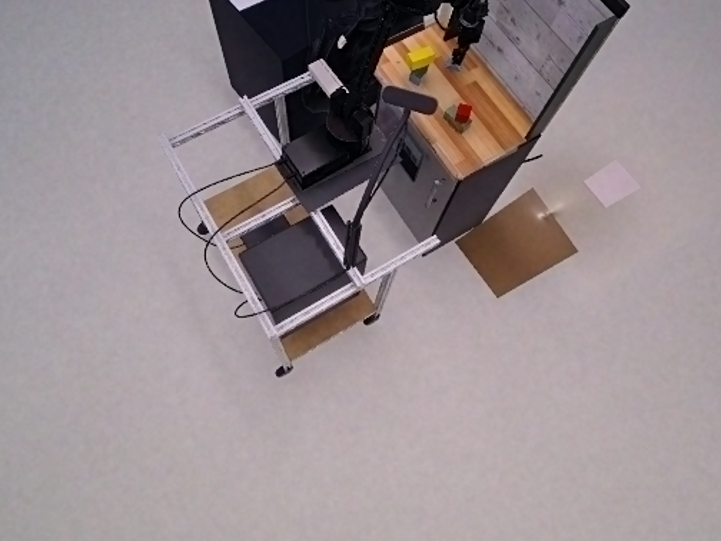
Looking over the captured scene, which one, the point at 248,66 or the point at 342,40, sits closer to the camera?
the point at 342,40

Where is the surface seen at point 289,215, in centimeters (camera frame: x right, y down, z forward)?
(-20.8, -16.2, 155.0)

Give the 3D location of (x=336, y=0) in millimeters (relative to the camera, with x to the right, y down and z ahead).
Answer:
(-61, -702, 1360)

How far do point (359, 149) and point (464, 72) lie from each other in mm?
370

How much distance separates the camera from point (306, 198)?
3.782 feet

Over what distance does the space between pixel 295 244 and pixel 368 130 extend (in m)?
0.302

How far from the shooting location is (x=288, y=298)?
1.161m

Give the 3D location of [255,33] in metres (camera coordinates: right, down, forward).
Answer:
(-0.277, -0.624, 1.372)

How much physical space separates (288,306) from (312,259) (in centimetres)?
11.8

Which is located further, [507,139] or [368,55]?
[507,139]

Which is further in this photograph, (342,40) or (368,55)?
(342,40)

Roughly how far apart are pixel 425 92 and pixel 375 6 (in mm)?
287

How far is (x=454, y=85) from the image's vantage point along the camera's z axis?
128.7 cm

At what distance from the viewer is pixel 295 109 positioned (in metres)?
1.558

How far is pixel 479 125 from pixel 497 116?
5.0cm

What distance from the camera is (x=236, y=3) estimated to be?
1384mm

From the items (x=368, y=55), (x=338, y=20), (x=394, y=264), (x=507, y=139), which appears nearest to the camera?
(x=368, y=55)

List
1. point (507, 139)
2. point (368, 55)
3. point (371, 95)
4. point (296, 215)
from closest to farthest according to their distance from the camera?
point (368, 55), point (507, 139), point (296, 215), point (371, 95)

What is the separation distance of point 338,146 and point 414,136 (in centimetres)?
27.0

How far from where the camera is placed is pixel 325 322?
1.456 m

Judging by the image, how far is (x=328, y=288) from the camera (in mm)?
1236

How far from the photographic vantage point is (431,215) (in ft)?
4.866

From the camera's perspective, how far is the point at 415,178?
1434 mm
